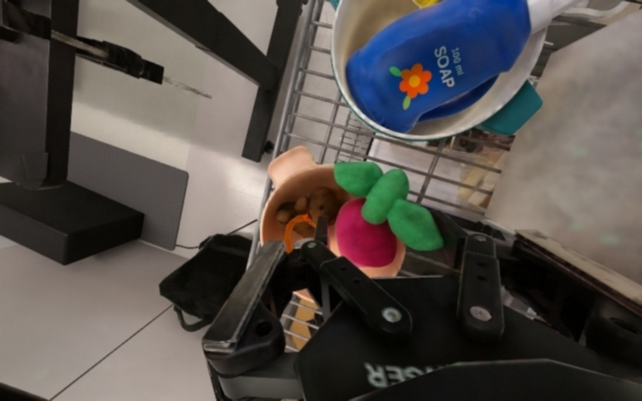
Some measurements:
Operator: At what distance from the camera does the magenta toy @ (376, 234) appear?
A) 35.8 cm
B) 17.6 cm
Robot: B
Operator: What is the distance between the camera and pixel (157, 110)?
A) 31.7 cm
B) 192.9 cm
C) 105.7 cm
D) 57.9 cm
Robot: C
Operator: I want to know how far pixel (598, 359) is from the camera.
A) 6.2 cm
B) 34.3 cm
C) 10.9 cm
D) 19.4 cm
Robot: A
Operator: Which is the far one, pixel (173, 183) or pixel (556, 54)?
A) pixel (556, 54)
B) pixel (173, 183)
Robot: B
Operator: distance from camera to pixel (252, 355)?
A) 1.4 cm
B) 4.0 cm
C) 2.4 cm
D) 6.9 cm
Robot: D
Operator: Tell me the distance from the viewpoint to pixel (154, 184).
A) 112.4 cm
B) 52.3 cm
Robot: A
